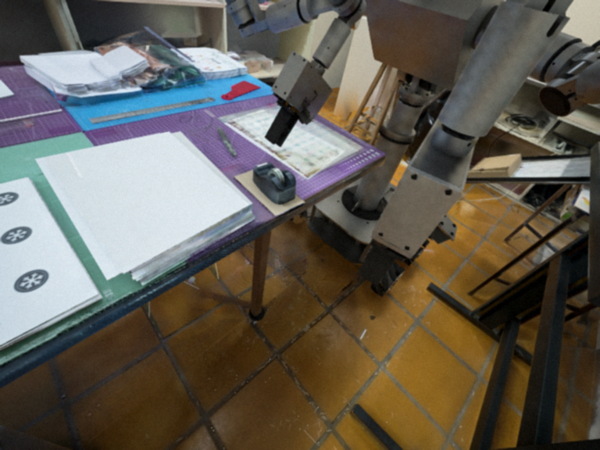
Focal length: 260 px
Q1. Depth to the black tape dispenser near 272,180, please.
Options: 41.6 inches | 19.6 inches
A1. 19.6 inches

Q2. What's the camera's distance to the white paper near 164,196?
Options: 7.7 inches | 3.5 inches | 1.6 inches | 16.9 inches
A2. 16.9 inches

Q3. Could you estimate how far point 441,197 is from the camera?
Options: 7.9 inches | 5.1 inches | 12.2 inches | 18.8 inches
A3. 7.9 inches

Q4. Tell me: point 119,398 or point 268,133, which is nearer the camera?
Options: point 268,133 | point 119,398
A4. point 268,133

